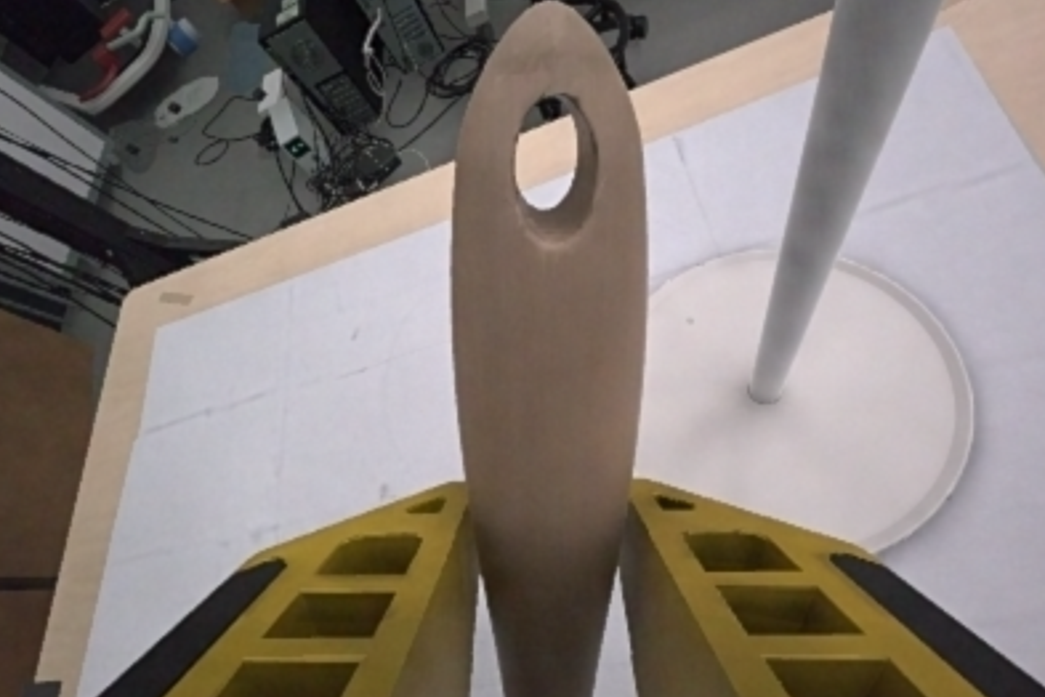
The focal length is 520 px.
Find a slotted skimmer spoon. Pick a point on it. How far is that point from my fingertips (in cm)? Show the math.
Where the fingertips would meet: pixel (547, 503), depth ~ 9.4 cm
Slotted skimmer spoon: pixel (546, 315), depth ~ 5.5 cm
Ahead = object depth - fingertip depth = 5.5 - 9.4 = -3.9 cm
Right of the fingertips ~ -0.2 cm
Down from the fingertips ~ -3.0 cm
Total distance = sqrt(ahead**2 + right**2 + down**2) = sqrt((-3.9)**2 + (-0.2)**2 + (-3.0)**2) = 4.9 cm
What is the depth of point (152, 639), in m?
0.44
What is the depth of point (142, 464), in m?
0.52
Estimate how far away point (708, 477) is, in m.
0.32
